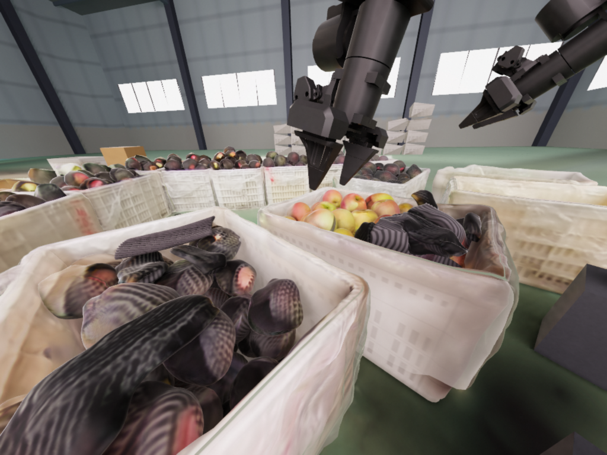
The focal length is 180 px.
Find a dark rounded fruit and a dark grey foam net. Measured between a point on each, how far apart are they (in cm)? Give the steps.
Dark rounded fruit: at (272, 315), depth ≈ 26.5 cm
Dark grey foam net: at (201, 231), depth ≈ 38.8 cm
Gap across the image ≈ 20.6 cm
Depth gap = 38.8 − 26.5 = 12.3 cm
Straight-line distance = √(gap across the image² + depth gap²) = √(20.6² + 12.3²) = 24.0 cm
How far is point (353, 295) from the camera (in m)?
0.225
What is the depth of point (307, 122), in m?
0.194
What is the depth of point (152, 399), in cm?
16.7
